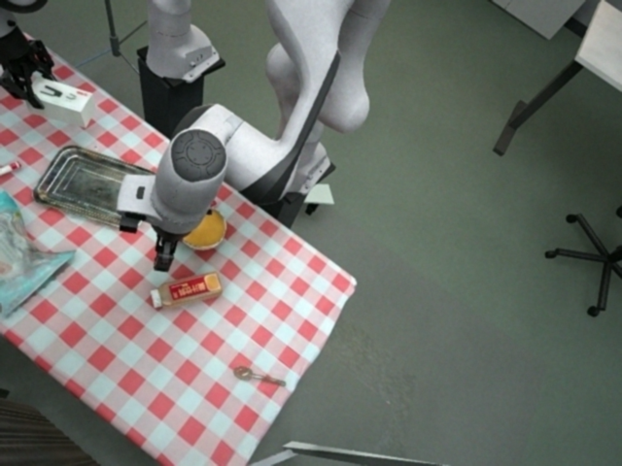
From the camera's point of view, which is nearer: the point at (x=177, y=11) or the white cardboard box at (x=60, y=100)? Answer: the white cardboard box at (x=60, y=100)
In this picture, how far from the camera is the spoon at (x=246, y=373), in inches? Answer: roughly 36.2 in
Give the depth of the point at (x=161, y=3) relative to the camera. (in inches) Answer: roughly 40.5 in
What is the distance between the camera and the light brown bottle at (x=204, y=282), in inches? Answer: roughly 37.3 in
